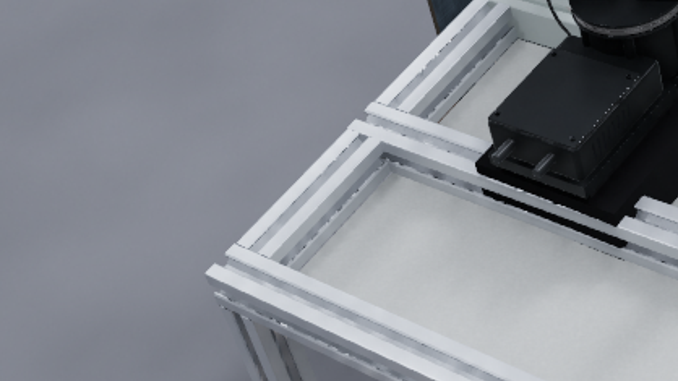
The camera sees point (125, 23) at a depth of 2.67 meters.
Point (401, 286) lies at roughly 1.48 meters from the camera.
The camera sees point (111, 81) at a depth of 2.57 meters.
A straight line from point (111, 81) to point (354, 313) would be 1.23 meters long.
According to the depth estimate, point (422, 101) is 1.58 meters from the camera.
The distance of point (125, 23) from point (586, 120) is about 1.39 meters.
